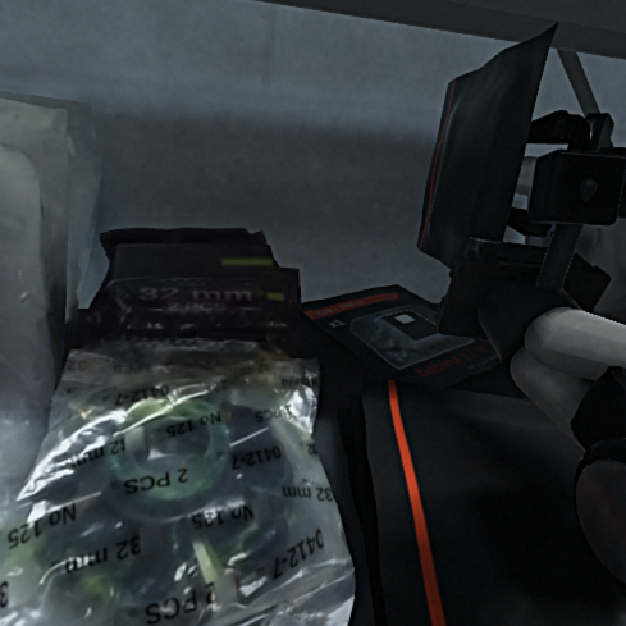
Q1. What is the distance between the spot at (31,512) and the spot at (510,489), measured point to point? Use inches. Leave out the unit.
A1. 10.8

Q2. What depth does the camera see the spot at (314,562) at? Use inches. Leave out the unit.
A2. 8.1

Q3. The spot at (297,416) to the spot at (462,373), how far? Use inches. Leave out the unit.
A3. 10.2

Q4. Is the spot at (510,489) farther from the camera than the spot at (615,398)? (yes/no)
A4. yes

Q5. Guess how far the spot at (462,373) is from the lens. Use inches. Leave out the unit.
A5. 18.5

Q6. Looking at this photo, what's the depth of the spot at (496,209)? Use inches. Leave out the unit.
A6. 13.9

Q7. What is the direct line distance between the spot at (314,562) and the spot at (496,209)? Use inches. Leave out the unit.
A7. 12.0

